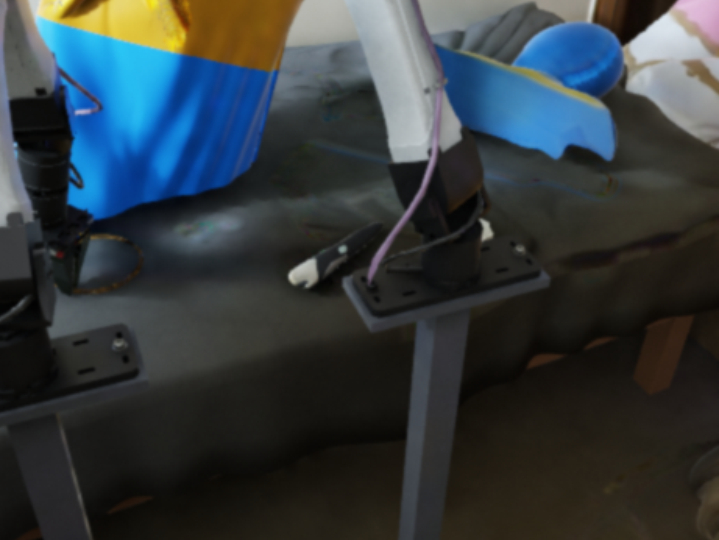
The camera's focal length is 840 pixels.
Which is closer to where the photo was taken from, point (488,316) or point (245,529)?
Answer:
point (488,316)
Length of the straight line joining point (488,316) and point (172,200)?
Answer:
0.49 m
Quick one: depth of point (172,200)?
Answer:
1.24 m
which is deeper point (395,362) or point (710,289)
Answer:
point (710,289)
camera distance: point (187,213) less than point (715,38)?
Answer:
yes
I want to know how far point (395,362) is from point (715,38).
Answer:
1.11 m
